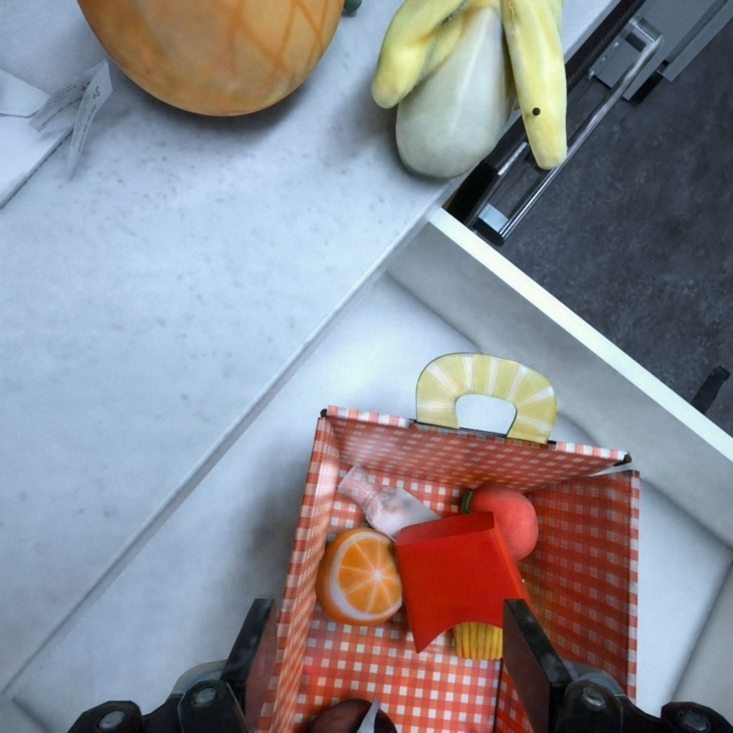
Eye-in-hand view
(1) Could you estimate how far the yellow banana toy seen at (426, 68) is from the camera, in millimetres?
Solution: 169 millimetres
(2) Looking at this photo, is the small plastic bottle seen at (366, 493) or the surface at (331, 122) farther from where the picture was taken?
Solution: the small plastic bottle seen at (366, 493)
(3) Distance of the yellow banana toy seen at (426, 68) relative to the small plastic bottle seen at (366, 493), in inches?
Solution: 9.1 inches
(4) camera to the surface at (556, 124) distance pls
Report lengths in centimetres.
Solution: 16.6 centimetres
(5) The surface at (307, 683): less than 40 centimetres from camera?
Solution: yes
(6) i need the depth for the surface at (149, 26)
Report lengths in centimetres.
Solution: 13.6 centimetres
